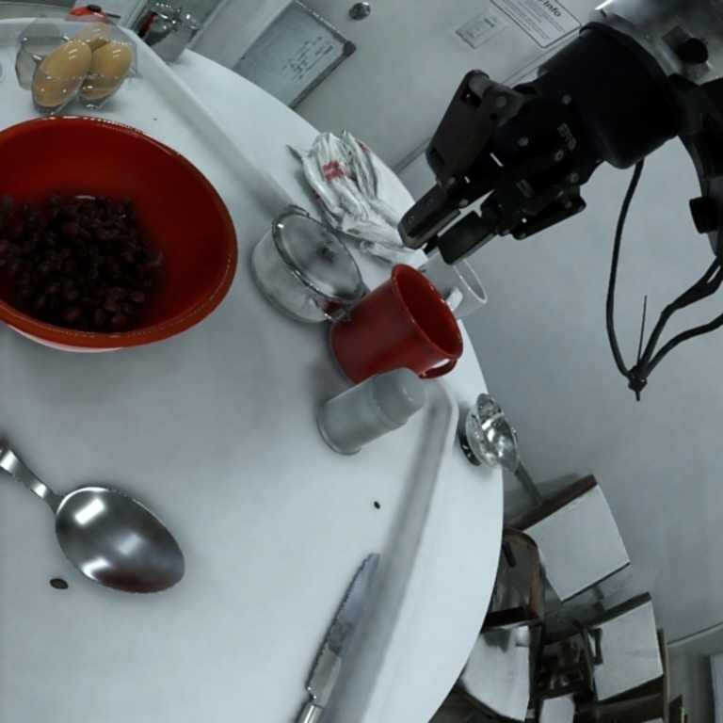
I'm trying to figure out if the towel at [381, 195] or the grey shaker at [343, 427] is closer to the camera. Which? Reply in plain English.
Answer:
Measured from the camera, the closer of the towel at [381, 195] and the grey shaker at [343, 427] is the grey shaker.
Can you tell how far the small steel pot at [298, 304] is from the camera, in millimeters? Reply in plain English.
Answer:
The small steel pot at [298, 304] lies at roughly 272 mm from the camera.
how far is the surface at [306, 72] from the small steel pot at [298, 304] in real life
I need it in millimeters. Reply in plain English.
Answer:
Going straight from the small steel pot at [298, 304] to the surface at [306, 72] covers 920 mm.
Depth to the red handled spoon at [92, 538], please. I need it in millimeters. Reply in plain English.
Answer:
The distance between the camera and the red handled spoon at [92, 538] comes out to 113 mm.
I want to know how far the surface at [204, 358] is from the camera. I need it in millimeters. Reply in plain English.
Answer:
From the viewpoint of this photo, the surface at [204, 358] is 209 mm away.
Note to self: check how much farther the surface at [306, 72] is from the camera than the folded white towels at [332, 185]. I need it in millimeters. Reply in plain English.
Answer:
Compared with the folded white towels at [332, 185], the surface at [306, 72] is farther from the lens by 372 mm.
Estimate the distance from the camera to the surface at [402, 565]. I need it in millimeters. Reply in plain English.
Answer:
Along the camera's viewing axis, the surface at [402, 565] is 219 mm out.
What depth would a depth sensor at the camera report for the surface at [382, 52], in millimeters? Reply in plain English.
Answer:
The estimated depth of the surface at [382, 52] from the camera is 702 mm.
